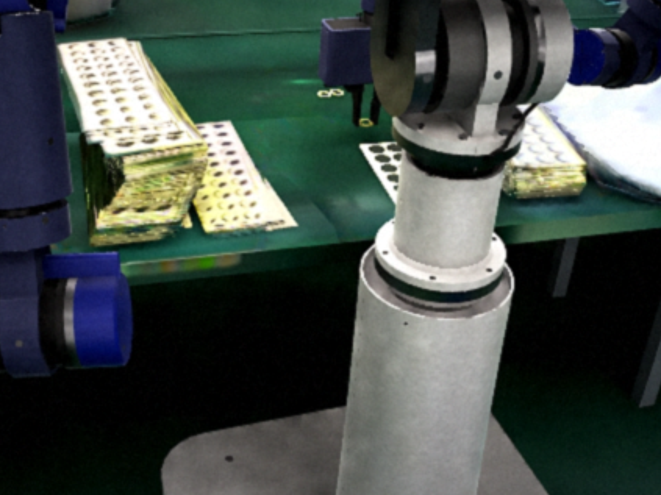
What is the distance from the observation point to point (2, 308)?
1.958 feet

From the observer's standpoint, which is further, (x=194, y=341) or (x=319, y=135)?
(x=194, y=341)

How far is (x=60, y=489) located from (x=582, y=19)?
1.40 m

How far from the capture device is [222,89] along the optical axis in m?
1.50

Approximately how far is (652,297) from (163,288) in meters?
1.25

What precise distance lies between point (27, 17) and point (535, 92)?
1.495 feet

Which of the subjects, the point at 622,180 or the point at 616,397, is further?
the point at 616,397

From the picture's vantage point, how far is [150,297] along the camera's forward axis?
2239mm

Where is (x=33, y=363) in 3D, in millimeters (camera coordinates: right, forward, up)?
(-197, 605, -77)

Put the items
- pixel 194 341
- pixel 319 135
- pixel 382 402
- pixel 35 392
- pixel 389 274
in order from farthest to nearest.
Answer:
pixel 194 341 > pixel 35 392 > pixel 319 135 > pixel 382 402 > pixel 389 274

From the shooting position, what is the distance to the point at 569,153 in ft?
4.14

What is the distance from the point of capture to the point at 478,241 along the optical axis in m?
0.90

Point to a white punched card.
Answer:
(89, 78)

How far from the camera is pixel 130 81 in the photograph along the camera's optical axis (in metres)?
1.19

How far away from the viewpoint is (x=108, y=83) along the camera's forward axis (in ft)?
3.88

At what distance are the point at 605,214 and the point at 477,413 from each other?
384 mm

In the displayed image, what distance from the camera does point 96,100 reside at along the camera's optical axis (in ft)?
3.73

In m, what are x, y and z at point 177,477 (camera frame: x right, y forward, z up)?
(-0.228, 1.359, -0.341)
